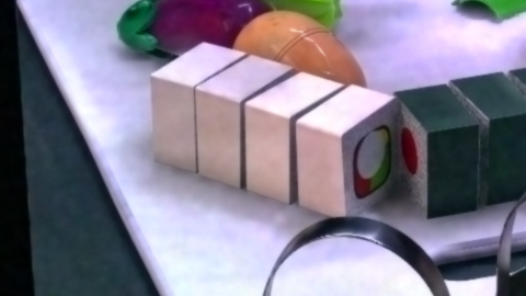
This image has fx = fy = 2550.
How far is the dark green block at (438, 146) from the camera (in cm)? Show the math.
True span ~ 5.0 cm
Edges: (434, 85), (444, 215)
Apparent span = sqrt((444 - 434)**2 + (215 - 85)**2) = 130 px
Distance = focal length * true span / apparent span = 2550 * 5.0 / 130 = 98.1 cm
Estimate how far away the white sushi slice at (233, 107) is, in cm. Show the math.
True span ~ 5.0 cm
Edges: (203, 176), (256, 56)
Apparent span = sqrt((256 - 203)**2 + (176 - 56)**2) = 131 px
Distance = focal length * true span / apparent span = 2550 * 5.0 / 131 = 97.3 cm
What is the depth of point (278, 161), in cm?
94.5
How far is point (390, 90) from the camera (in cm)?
104.1
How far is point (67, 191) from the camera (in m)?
0.98
